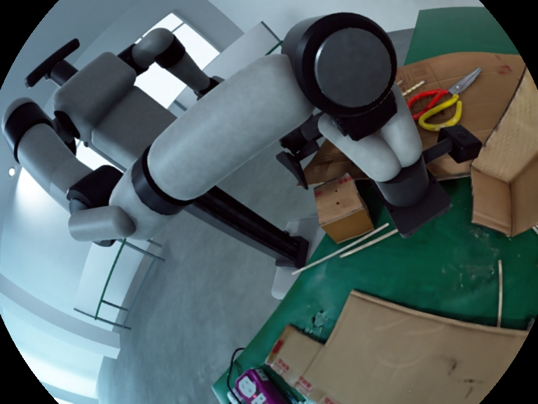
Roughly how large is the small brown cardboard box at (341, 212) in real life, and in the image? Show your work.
True span ≈ 10.6 cm
Endpoints: (325, 181), (354, 237)
Apparent span = √((354 - 325)² + (237 - 181)²) = 63 px
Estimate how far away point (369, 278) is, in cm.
26.5
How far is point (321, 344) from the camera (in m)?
0.243
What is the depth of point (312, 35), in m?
0.071
